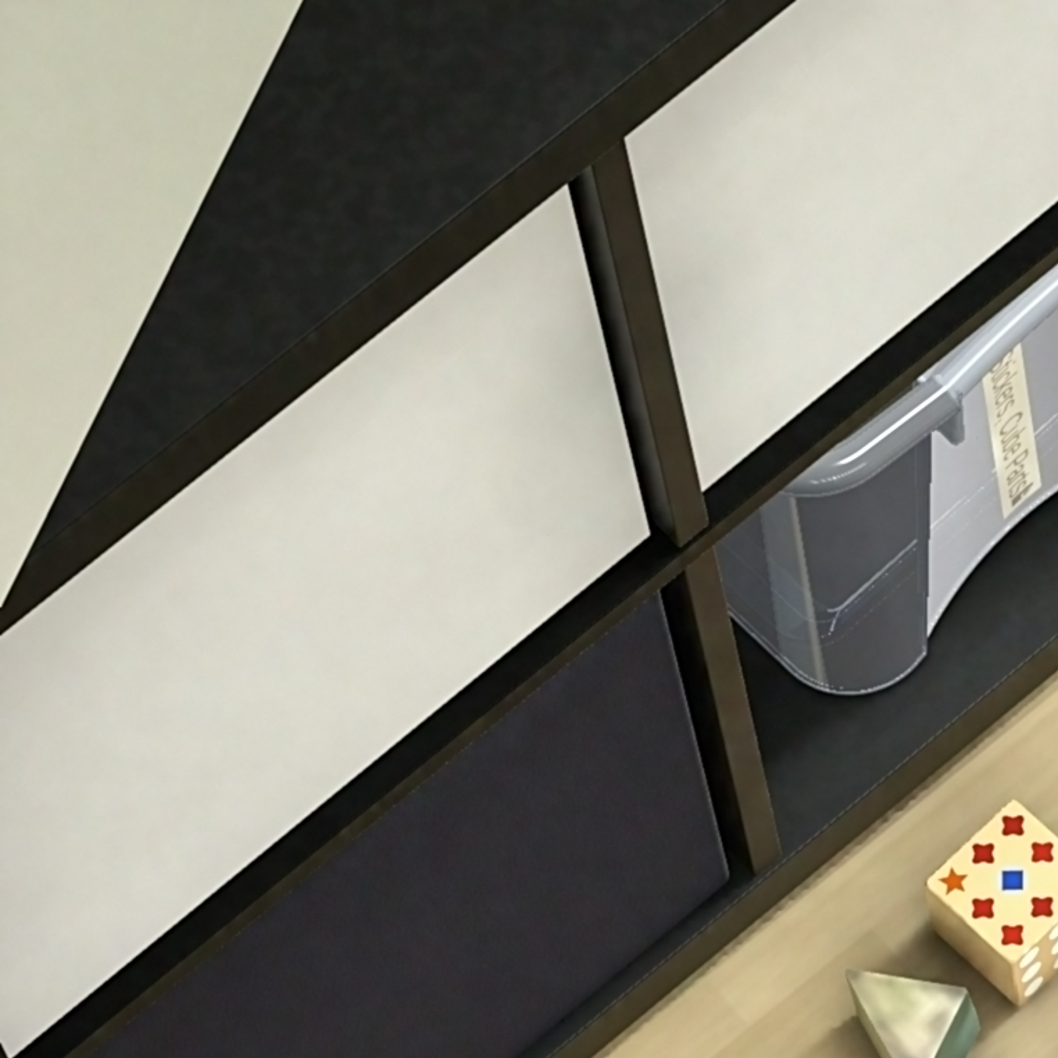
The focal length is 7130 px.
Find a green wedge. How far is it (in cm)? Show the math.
Location: (924, 1017)
Edges: (880, 1054), (973, 1004)
Apparent span = sqrt((973 - 880)**2 + (1054 - 1004)**2) = 106 px
Actual span ~ 4.7 cm
Depth = focal length * actual span / apparent span = 7130 * 4.7 / 106 = 316.1 cm
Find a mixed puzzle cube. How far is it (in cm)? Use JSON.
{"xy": [1007, 885], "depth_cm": 316.7}
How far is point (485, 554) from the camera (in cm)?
277.0
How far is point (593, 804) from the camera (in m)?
3.02
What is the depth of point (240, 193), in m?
2.52
